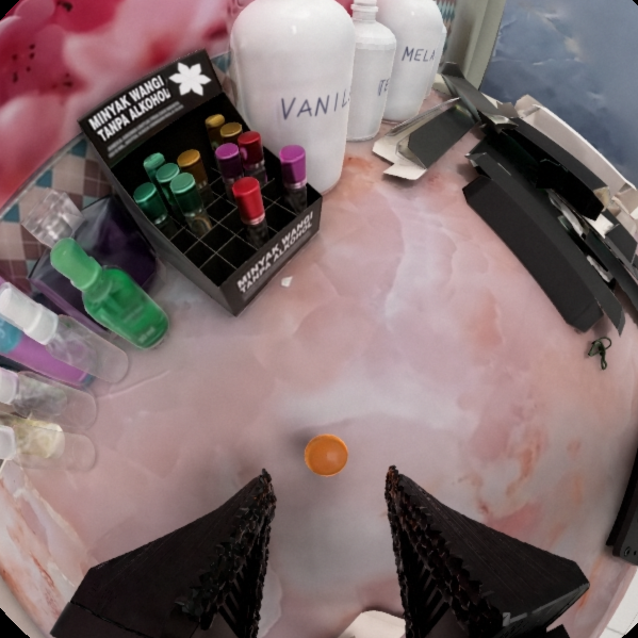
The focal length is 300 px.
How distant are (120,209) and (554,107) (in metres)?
0.76

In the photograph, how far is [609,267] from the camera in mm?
230

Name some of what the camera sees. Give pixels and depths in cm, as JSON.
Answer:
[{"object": "black carton", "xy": [540, 235], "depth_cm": 23.5}, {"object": "small clear spray bottle", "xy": [54, 447], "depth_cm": 13.1}, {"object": "roll-on bottle", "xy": [312, 460], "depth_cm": 10.4}]

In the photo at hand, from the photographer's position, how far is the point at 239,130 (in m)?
0.19

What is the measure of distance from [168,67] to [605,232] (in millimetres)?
461

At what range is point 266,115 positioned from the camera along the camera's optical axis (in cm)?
18.3

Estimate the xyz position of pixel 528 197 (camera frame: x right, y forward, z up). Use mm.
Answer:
(229, 256, 132)

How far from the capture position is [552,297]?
0.23 metres

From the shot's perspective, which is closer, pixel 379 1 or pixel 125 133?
pixel 125 133

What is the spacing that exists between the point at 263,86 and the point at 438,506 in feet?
0.78

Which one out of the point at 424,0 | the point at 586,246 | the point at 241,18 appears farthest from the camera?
the point at 586,246

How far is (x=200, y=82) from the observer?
157mm

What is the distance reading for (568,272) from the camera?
0.22 meters

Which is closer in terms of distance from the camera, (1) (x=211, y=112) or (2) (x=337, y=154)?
(1) (x=211, y=112)

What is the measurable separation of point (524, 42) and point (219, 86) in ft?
2.07

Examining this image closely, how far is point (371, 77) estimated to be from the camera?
23.3 centimetres

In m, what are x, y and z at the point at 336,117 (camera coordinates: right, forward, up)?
(0.012, 0.196, 0.154)

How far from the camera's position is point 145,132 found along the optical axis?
149 mm
